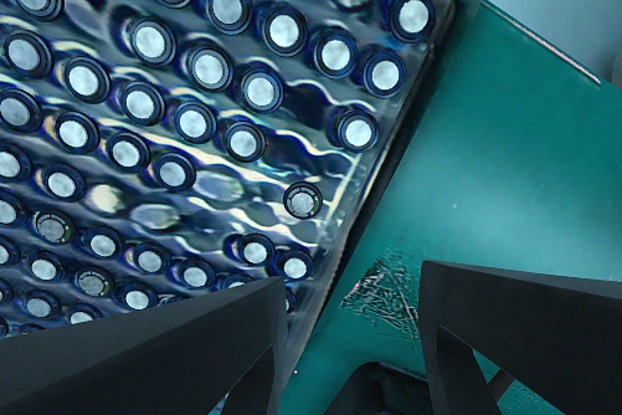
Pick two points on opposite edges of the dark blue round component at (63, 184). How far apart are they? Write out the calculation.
True span ≈ 1.4 cm
Opposite edges: (53, 195), (78, 170)
Span in the image = sqrt((78 - 53)^2 + (195 - 170)^2) = 35 px
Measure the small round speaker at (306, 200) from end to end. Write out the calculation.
True span ≈ 1.6 cm
Opposite edges: (283, 200), (322, 200)
Span in the image = 322 - 283 = 39 px
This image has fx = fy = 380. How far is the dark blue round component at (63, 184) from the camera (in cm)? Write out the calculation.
Distance from the camera = focal length * true span / span in the image = 380 * 1.4 / 35 = 15.2 cm
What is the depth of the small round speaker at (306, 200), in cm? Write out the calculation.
Distance from the camera = focal length * true span / span in the image = 380 * 1.6 / 39 = 15.6 cm
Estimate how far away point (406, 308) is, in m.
0.191
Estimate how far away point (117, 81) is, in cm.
13.5
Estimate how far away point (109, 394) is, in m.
0.022
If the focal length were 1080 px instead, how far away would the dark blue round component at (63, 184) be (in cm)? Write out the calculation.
Distance from the camera = focal length * true span / span in the image = 1080 * 1.4 / 35 = 43.2 cm
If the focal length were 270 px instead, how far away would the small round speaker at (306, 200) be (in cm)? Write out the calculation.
Distance from the camera = focal length * true span / span in the image = 270 * 1.6 / 39 = 11.1 cm
